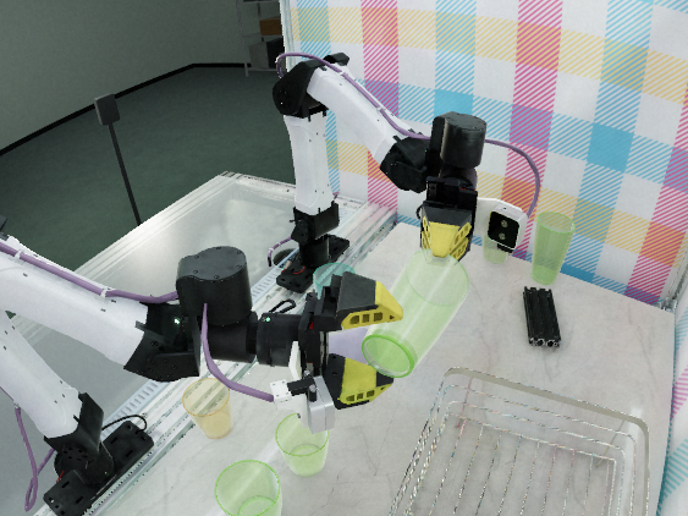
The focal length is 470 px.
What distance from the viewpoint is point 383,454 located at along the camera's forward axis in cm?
65.3

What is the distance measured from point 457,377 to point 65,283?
61.8 cm

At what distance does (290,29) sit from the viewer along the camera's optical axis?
3.577 ft

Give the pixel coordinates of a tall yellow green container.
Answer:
(552, 226)

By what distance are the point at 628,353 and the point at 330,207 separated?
2.137ft

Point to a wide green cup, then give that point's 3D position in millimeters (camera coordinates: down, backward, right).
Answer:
(238, 498), at (327, -572, -140)

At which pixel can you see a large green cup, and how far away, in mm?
(394, 344), 450 mm

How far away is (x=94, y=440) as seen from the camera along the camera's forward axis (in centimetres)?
52.0

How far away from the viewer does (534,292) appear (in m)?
0.907

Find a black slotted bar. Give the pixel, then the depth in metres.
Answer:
(540, 322), 0.838 metres

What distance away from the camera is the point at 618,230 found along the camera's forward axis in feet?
3.030

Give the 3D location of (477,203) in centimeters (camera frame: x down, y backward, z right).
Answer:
(-6.9, -57.6, 16.8)

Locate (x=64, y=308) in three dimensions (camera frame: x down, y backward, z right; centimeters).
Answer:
(4.6, -39.7, -27.0)

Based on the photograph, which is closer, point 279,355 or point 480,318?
point 279,355

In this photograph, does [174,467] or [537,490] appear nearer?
[537,490]

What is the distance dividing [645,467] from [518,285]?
1.693 feet

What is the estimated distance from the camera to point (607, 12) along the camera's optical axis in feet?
2.339

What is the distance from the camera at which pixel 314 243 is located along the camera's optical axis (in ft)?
3.155

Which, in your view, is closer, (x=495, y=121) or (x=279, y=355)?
(x=279, y=355)

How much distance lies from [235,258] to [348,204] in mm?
837

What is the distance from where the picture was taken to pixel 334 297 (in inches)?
17.41

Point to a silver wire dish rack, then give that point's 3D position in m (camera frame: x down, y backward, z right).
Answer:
(633, 418), at (0.213, -0.547, 0.410)

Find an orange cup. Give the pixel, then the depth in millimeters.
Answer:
[199, 405], 693 millimeters
